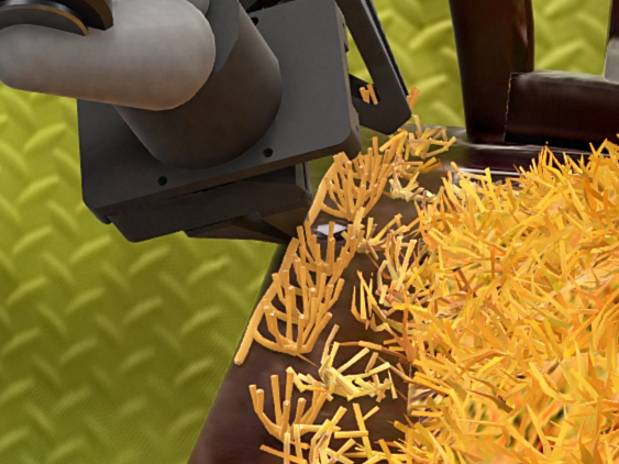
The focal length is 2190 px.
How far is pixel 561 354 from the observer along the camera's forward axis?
0.641m

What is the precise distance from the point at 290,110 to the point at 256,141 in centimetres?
1.6

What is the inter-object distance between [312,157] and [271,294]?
0.061m

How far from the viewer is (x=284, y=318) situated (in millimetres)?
784

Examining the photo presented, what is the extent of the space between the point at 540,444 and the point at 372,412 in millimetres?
70

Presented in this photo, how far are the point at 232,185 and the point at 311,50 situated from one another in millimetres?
56

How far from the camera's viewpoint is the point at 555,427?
24.35 inches

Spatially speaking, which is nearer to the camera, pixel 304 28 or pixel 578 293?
pixel 578 293

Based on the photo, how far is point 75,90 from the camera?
70.7cm

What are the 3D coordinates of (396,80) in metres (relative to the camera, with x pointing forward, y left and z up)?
(0.959, -0.038, 0.066)

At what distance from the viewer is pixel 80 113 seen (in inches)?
31.77

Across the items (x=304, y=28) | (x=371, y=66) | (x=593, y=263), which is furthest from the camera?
(x=371, y=66)

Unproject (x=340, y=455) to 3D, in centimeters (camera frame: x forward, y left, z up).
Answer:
(65.3, -0.9, -6.7)

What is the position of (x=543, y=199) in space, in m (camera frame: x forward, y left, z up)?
(0.784, -0.083, 0.012)

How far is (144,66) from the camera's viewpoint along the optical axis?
71.6 centimetres

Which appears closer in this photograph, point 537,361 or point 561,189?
point 537,361

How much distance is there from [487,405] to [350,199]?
0.877 feet

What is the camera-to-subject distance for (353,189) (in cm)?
93.1

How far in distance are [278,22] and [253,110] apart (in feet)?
0.156

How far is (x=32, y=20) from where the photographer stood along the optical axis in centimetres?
69.1

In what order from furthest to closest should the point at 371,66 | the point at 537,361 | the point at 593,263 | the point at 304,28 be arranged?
the point at 371,66, the point at 304,28, the point at 593,263, the point at 537,361

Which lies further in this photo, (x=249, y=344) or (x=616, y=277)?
(x=249, y=344)

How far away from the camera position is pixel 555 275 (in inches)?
28.51
